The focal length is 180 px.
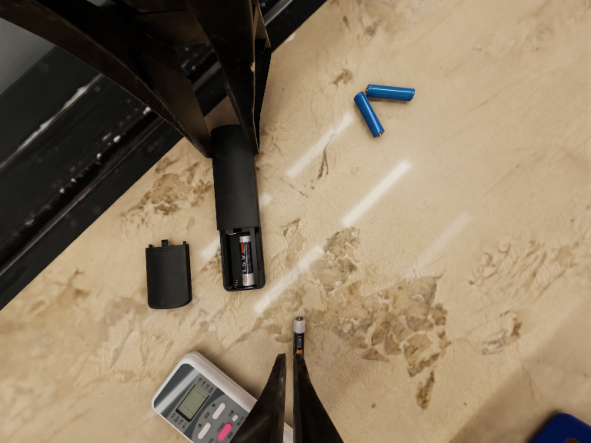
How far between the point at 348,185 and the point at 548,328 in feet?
0.726

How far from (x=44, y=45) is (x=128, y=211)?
0.184 metres

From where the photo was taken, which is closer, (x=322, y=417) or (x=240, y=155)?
(x=322, y=417)

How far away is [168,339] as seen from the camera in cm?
16.8

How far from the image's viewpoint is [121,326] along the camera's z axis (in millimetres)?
170

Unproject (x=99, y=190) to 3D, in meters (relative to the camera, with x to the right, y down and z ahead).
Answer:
(-0.206, -0.033, 0.190)

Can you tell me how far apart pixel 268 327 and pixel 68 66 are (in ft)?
1.044

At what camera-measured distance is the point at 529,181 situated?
0.564 feet

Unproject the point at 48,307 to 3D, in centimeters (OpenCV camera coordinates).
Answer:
(-23.5, 8.1, 17.2)

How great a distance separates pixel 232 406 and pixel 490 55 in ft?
1.315

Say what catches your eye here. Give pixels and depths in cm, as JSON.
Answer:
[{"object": "blue battery", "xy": [384, 93], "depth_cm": 17.0}, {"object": "black remote control", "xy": [229, 163], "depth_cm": 16.1}]

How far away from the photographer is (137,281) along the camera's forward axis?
0.564 feet

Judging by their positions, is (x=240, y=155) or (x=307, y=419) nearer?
(x=307, y=419)

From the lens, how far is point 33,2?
59 millimetres

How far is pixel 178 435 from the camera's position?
0.536ft

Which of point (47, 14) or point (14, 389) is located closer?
point (47, 14)

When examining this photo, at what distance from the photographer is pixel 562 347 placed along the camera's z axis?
0.163 meters

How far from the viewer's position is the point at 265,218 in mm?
174
